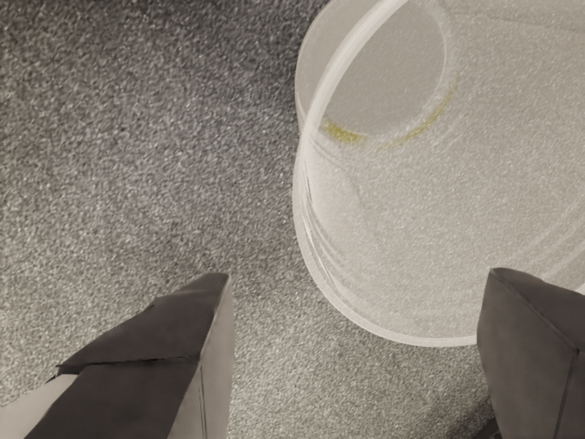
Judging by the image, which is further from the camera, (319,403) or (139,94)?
(319,403)

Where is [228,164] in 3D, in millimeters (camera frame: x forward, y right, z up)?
(214, -20, 17)

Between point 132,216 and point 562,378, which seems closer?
point 562,378

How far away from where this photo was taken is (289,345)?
25.7 cm

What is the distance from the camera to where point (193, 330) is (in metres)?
0.064

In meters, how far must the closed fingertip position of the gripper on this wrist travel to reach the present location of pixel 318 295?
0.163

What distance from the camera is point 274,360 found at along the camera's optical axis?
0.847 feet

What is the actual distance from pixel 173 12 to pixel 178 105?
2.6 centimetres

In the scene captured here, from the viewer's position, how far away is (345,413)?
283 mm

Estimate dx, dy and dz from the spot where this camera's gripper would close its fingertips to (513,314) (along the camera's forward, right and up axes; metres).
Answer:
(-0.013, 0.016, -0.001)

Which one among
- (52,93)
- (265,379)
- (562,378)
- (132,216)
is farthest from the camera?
(265,379)

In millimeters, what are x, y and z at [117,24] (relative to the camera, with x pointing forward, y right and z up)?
(184, -47, 52)

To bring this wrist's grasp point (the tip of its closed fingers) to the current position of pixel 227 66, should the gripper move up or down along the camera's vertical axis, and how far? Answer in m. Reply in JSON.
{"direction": "up", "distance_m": 0.053}

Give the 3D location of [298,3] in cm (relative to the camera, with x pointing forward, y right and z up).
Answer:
(19.5, 0.2, 6.1)

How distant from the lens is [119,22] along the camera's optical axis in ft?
0.605

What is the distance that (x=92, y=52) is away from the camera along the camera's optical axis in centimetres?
18.6

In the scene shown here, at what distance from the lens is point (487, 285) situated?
8.5 cm

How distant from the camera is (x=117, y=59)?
0.620 ft

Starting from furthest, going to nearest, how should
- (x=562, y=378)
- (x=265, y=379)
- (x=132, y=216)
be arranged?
(x=265, y=379) → (x=132, y=216) → (x=562, y=378)

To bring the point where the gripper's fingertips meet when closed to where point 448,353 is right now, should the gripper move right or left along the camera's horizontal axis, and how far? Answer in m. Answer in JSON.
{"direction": "right", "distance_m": 0.056}

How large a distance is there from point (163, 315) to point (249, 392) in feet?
0.667

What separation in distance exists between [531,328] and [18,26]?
0.157m

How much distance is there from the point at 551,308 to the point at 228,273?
0.172m

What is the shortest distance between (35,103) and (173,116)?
0.038 metres

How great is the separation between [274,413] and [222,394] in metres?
0.205

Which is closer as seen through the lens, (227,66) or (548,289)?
(548,289)

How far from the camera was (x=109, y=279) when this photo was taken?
0.727 feet
